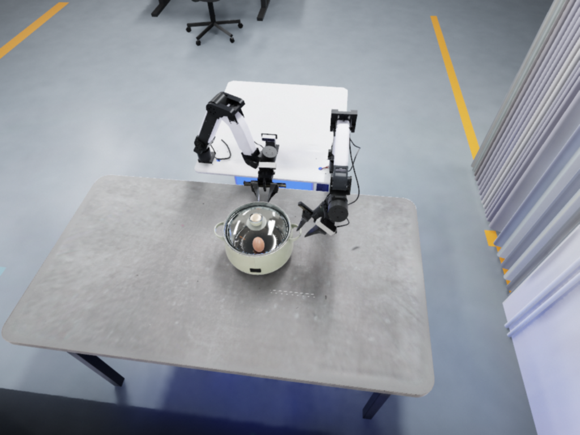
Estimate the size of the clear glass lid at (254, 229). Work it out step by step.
Actual size ≈ 23.5 cm
Edge pixels: (222, 229), (290, 229)
Size in pixels = 290 − 222 = 68 px
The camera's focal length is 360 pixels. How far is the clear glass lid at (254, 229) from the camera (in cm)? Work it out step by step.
Depth = focal length × actual size / size in pixels = 360 × 23.5 / 68 = 124.4 cm
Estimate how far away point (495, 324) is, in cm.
195.7
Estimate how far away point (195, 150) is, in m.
1.60
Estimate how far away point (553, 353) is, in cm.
157.3
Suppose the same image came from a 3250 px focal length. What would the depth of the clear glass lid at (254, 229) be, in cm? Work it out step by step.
Depth = focal length × actual size / size in pixels = 3250 × 23.5 / 68 = 1123.2 cm
